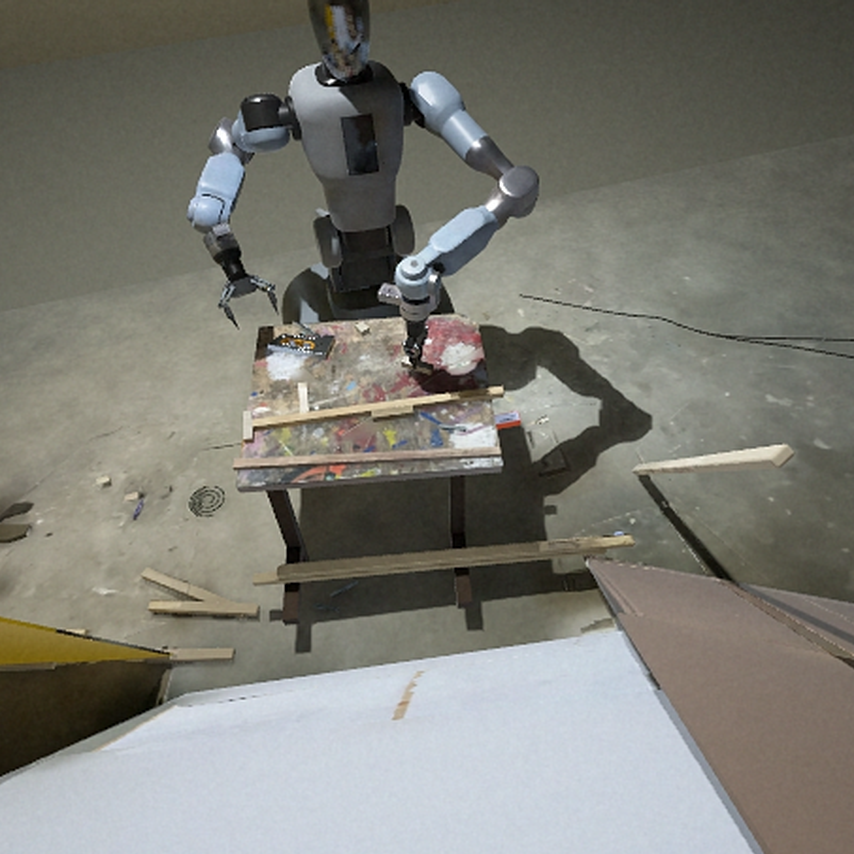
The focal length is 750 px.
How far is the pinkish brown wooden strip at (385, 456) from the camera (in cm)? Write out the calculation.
Real size ≈ 64.7 cm
Edges: (234, 464), (501, 451)
Size in pixels = √((501 − 234)² + (464 − 451)²) = 267 px
Depth = focal length × real size ÷ size in pixels = 750 × 64.7 ÷ 267 = 181.7 cm
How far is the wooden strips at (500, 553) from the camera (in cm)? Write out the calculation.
Real size ≈ 104.3 cm
Edges: (252, 576), (635, 542)
Size in pixels = √((635 − 252)² + (576 − 542)²) = 385 px
Depth = focal length × real size ÷ size in pixels = 750 × 104.3 ÷ 385 = 203.2 cm
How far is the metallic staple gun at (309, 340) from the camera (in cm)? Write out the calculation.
Real size ≈ 15.1 cm
Edges: (280, 335), (333, 345)
Size in pixels = √((333 − 280)² + (345 − 335)²) = 54 px
Depth = focal length × real size ÷ size in pixels = 750 × 15.1 ÷ 54 = 209.7 cm
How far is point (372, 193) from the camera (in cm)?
197.1
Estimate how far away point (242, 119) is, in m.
1.86
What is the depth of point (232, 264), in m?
1.90
